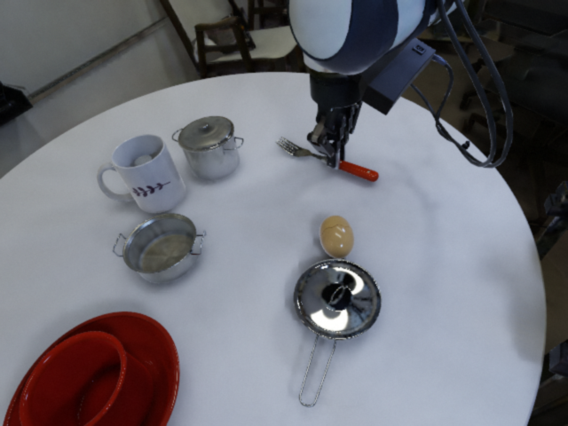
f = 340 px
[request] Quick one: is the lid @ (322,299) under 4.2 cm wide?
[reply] no
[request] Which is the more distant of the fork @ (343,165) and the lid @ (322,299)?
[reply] fork
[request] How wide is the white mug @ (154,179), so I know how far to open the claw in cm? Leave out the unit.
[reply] 12.4
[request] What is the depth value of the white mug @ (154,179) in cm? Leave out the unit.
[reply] 49.7
